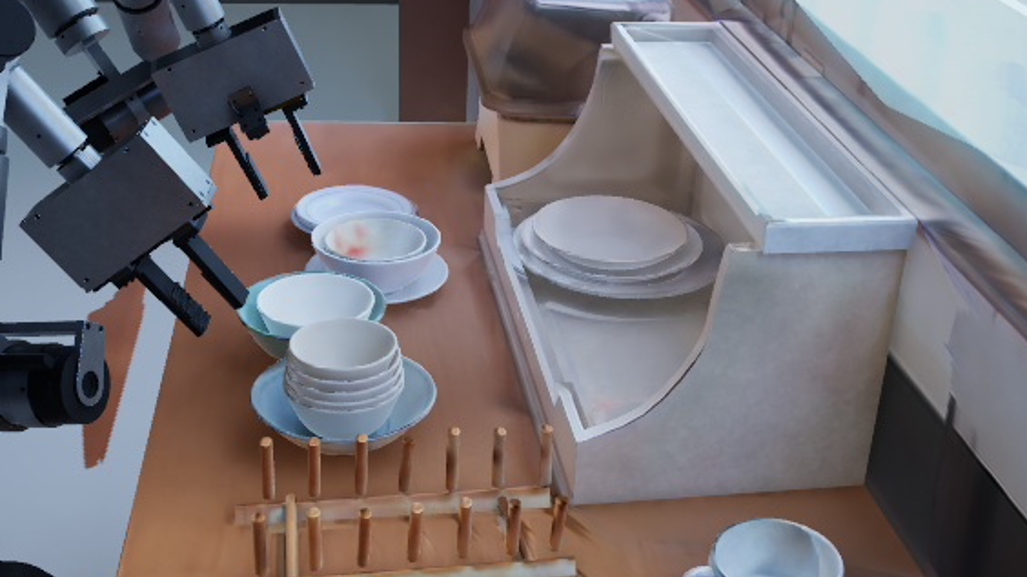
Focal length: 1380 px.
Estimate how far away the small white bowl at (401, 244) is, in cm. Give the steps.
Real size ≈ 11.3 cm
Opposite edges: (324, 240), (425, 240)
Size in pixels = 425 − 324 = 101 px
Depth = focal length × real size ÷ size in pixels = 1380 × 11.3 ÷ 101 = 154.4 cm
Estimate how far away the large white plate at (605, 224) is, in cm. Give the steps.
Real size ≈ 18.0 cm
Opposite edges: (533, 232), (687, 232)
Size in pixels = 687 − 533 = 154 px
Depth = focal length × real size ÷ size in pixels = 1380 × 18.0 ÷ 154 = 161.3 cm
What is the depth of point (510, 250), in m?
1.56
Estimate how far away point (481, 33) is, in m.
1.87
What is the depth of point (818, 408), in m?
1.22
